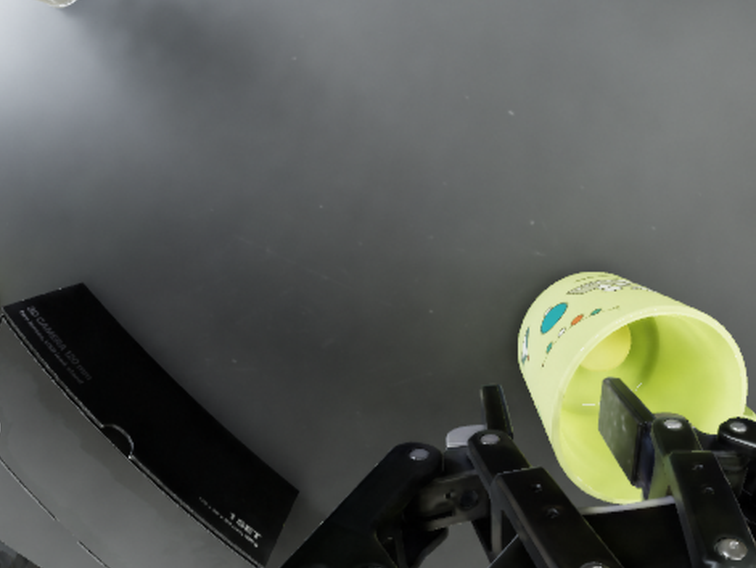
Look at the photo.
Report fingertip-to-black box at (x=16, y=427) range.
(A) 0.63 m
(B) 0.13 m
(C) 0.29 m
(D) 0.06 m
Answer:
C
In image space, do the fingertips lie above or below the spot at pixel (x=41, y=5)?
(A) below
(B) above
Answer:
A
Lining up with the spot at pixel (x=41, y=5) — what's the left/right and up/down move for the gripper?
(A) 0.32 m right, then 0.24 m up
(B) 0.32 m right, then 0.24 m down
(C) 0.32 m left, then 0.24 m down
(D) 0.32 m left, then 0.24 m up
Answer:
D
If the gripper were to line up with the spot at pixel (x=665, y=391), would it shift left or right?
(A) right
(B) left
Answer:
A
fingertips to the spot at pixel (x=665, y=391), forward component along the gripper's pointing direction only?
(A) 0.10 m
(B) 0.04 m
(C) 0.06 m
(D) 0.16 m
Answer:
C
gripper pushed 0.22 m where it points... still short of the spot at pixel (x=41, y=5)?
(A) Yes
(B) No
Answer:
B
